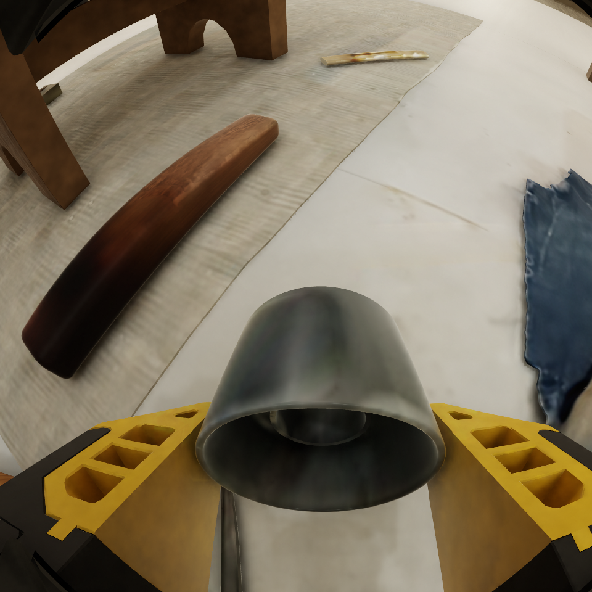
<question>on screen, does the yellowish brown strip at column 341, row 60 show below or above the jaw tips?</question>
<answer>above</answer>
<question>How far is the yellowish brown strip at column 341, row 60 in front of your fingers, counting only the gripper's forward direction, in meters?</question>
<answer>0.35 m</answer>
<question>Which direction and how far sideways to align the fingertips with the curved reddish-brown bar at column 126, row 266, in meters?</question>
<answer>left by 0.11 m</answer>
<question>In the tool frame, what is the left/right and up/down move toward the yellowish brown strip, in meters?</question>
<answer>right by 0.02 m, then up by 0.19 m</answer>
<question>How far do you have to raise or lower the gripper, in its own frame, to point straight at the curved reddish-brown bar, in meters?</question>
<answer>up by 0.02 m</answer>
